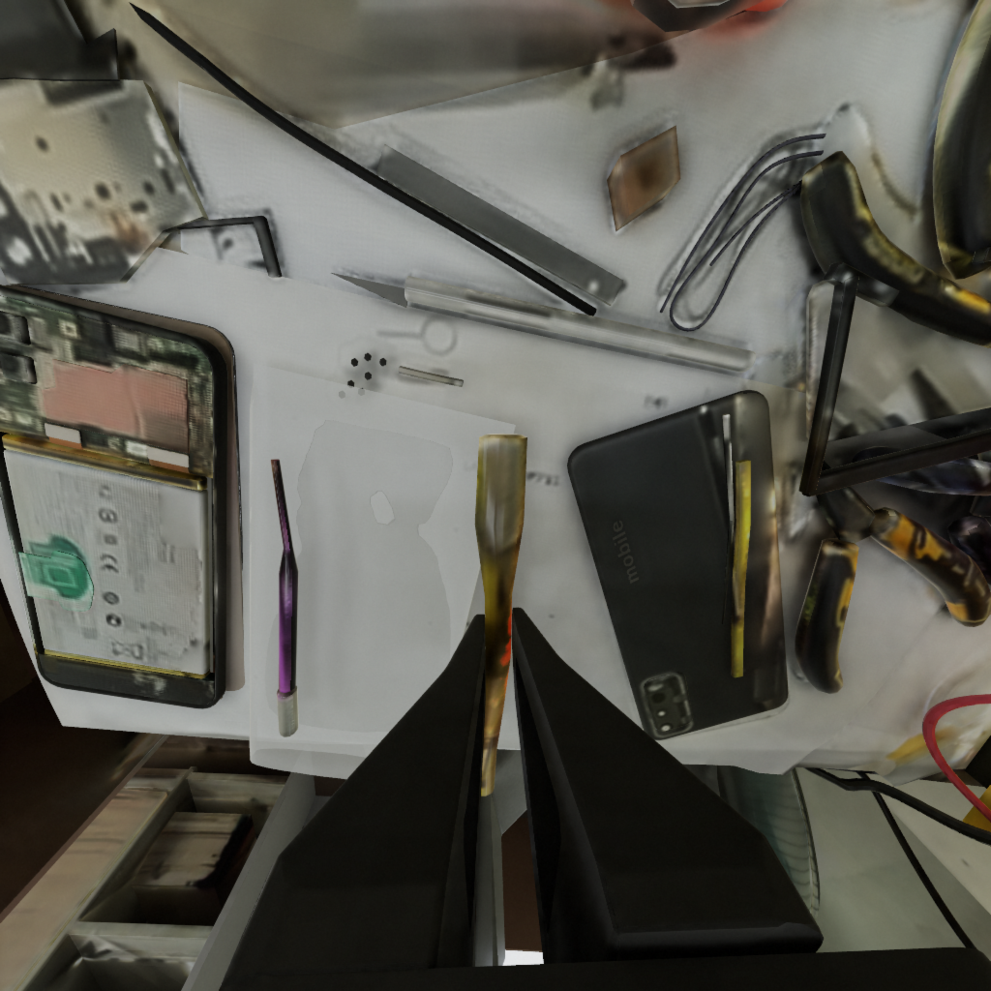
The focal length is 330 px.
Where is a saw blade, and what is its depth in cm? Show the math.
Location: (518, 239)
Edges: (379, 159), (617, 294)
Size in pixels = sqrt((617 - 379)**2 + (294 - 159)**2) = 274 px
True size ~ 8.3 cm
Depth = focal length * true size / size in pixels = 330 * 8.3 / 274 = 10.0 cm
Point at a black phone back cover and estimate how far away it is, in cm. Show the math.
Location: (663, 526)
Edges: (603, 595), (778, 543)
Size in pixels = sqrt((778 - 603)**2 + (595 - 543)**2) = 183 px
True size ~ 7.6 cm
Depth = focal length * true size / size in pixels = 330 * 7.6 / 183 = 13.7 cm
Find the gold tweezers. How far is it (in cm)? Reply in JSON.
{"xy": [502, 515], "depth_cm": 8.9}
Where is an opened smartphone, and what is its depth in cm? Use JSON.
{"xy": [121, 537], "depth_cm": 12.4}
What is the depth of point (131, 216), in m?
0.099
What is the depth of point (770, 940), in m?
0.030
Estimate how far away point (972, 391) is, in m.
0.117
